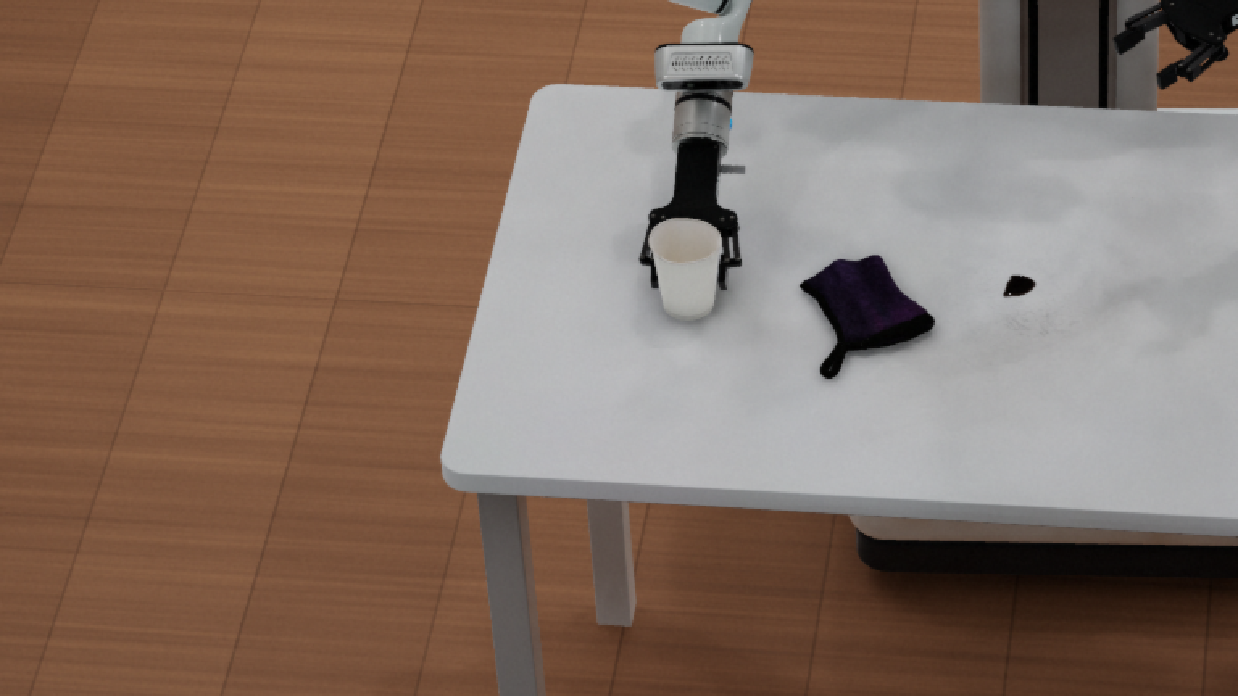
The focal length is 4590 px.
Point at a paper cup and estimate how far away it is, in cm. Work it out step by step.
Position in the image: (685, 297)
Edge pixels: (675, 317), (688, 217)
Apparent size = √((688 − 675)² + (317 − 217)²) = 101 px
Physical size ≈ 9.9 cm
Distance from the camera = focal length × physical size / apparent size = 4590 × 9.9 / 101 = 449.9 cm
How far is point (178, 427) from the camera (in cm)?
557.1
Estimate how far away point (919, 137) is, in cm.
473.4
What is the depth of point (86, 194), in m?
5.92
